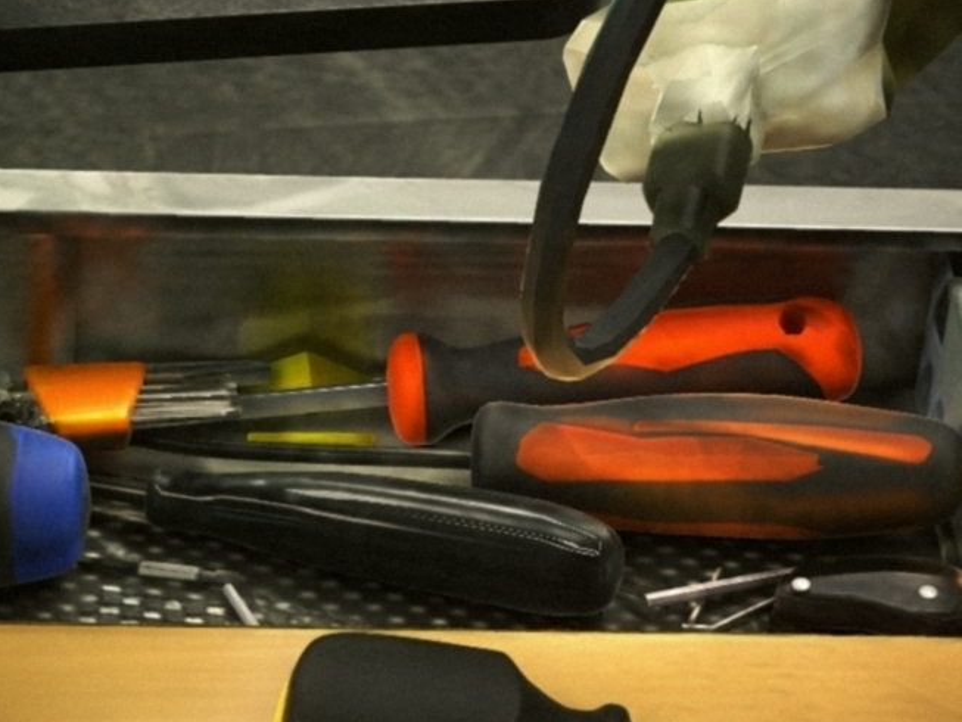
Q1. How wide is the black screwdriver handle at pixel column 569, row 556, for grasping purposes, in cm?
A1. ~2.2 cm

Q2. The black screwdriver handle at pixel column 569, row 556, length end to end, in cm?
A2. ~10.8 cm

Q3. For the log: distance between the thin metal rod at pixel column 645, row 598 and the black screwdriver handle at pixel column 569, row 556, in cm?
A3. ~2.5 cm

